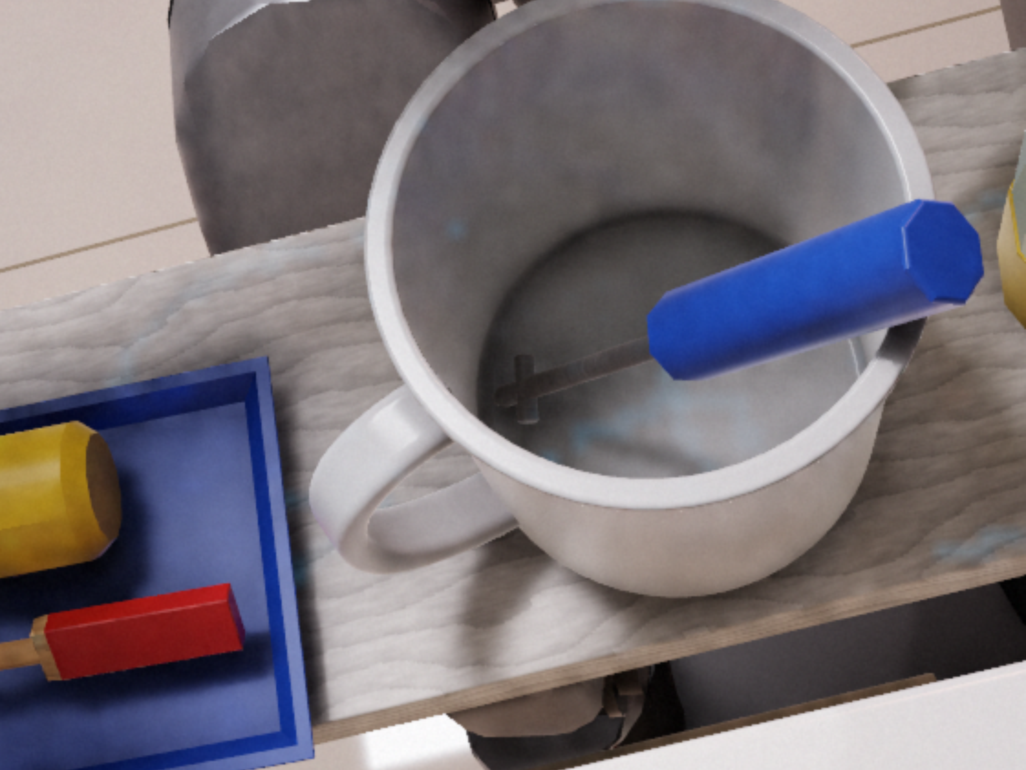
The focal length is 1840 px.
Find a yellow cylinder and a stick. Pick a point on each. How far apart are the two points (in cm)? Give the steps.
Yellow cylinder: pixel (0, 514), depth ~ 34.4 cm
Stick: pixel (119, 648), depth ~ 34.2 cm
Difference in the image plane ~ 3.3 cm
Depth difference = 34.4 - 34.2 = 0.2 cm
Straight-line distance = sqrt(difference in the image plane**2 + depth difference**2) = sqrt(3.3**2 + 0.2**2) = 3.3 cm
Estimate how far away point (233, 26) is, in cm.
48.0
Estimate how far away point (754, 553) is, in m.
0.32
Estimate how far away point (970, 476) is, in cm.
34.7
